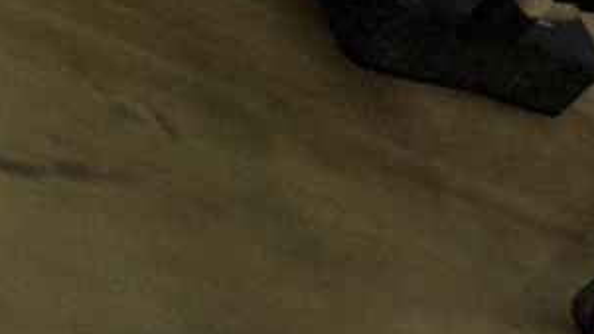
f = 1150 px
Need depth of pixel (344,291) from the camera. Roughly 32.0 cm
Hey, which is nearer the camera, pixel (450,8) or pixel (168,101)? Pixel (168,101)
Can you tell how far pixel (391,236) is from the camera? Roughly 35.1 cm
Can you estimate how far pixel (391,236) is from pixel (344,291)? Roughly 3.7 cm
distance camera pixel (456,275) Roughly 36.1 cm
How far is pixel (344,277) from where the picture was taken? Roughly 32.4 cm
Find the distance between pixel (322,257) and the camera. Roughly 32.3 cm
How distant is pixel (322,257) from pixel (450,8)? Roughly 12.2 cm
